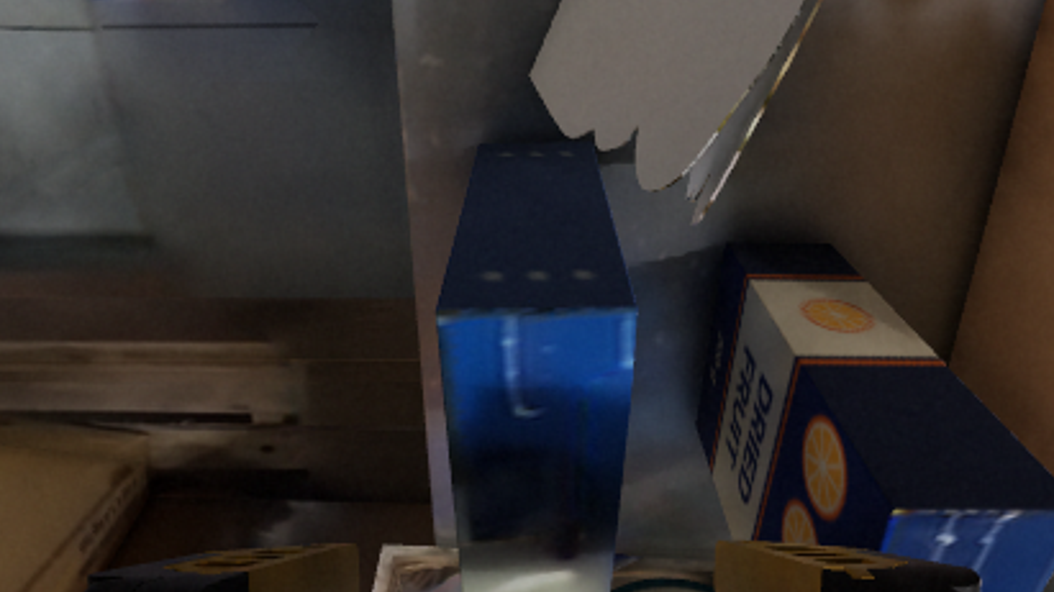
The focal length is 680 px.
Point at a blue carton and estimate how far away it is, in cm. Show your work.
Location: (532, 357)
Edges: (441, 381), (630, 381)
Apparent size = 630 - 441 = 189 px
True size: about 4.9 cm
Distance from the camera = focal length * true size / apparent size = 680 * 4.9 / 189 = 17.6 cm
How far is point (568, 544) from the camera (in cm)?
20.3
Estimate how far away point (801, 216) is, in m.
0.312
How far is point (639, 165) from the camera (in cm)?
18.3
